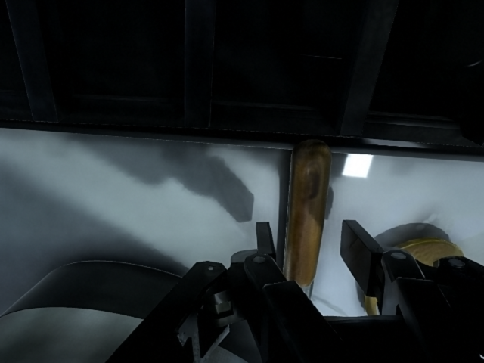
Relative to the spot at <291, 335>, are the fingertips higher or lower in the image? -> higher
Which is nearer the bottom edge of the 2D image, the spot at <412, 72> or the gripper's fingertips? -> the gripper's fingertips
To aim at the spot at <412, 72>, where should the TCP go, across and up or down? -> 57 millimeters right; 86 millimeters up
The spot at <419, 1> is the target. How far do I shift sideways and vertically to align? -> 53 millimeters right; 119 millimeters up
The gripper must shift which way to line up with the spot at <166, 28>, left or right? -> left
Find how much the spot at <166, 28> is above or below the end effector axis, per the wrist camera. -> 106 millimeters up
